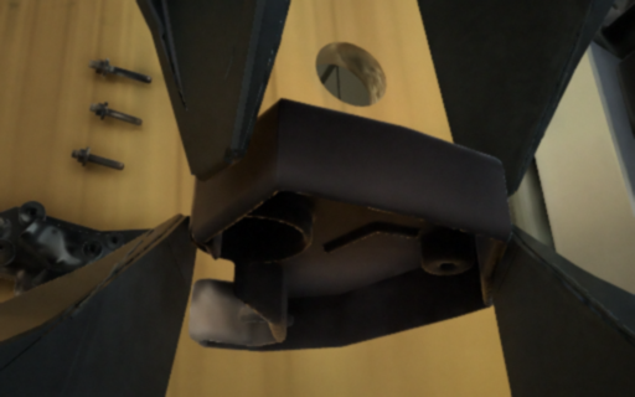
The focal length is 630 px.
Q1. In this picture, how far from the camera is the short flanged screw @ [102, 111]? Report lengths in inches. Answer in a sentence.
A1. The estimated depth of the short flanged screw @ [102, 111] from the camera is 13.0 in.

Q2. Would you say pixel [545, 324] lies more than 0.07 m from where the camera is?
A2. yes

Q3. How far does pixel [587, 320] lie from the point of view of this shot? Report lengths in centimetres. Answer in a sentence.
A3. Pixel [587, 320] has a depth from the camera of 9.3 cm.

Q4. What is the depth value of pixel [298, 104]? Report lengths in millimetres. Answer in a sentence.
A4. Along the camera's viewing axis, pixel [298, 104] is 110 mm out.

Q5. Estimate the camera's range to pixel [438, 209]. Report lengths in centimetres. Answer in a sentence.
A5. Along the camera's viewing axis, pixel [438, 209] is 11.2 cm out.

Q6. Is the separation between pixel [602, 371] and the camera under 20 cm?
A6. yes

